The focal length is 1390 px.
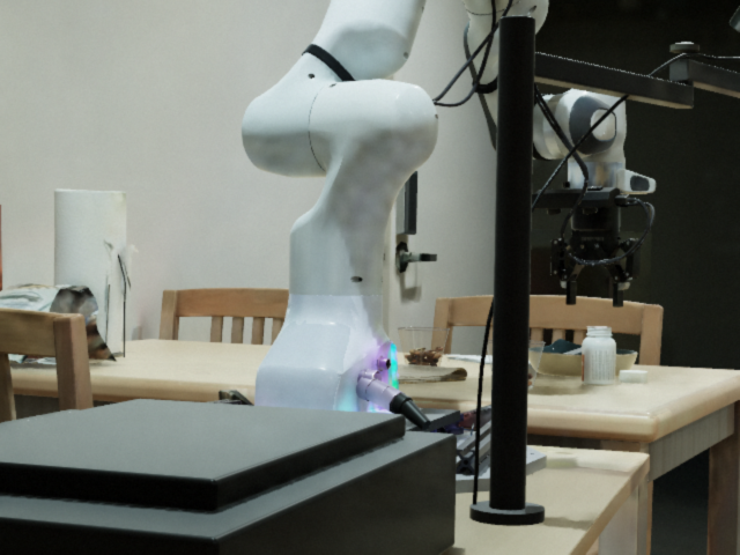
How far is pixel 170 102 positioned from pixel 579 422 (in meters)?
1.681

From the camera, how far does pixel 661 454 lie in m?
1.902

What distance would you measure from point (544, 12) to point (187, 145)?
1486mm

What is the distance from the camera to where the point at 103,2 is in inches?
115.54

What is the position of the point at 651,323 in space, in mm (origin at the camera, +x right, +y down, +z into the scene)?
(539, 87, 2651)

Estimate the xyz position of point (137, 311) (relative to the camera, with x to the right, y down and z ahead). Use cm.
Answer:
(-51.6, 7.6, 307.0)

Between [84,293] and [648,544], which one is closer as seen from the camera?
[84,293]

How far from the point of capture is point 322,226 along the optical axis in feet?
5.167

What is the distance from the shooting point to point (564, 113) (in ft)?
6.628

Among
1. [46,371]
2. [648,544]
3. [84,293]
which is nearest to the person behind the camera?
[46,371]

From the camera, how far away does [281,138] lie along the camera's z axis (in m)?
1.607

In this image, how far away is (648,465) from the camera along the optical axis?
1615 millimetres

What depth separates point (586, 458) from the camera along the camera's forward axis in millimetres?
1590

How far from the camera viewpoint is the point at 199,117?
3.275m

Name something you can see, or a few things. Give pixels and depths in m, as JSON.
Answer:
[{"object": "white pill bottle", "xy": [599, 357], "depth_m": 2.071}, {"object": "clear cup", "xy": [428, 345], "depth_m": 2.263}]

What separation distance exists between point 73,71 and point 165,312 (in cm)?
56.3

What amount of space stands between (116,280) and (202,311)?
2.099ft

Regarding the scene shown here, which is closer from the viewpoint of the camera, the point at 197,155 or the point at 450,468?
the point at 450,468
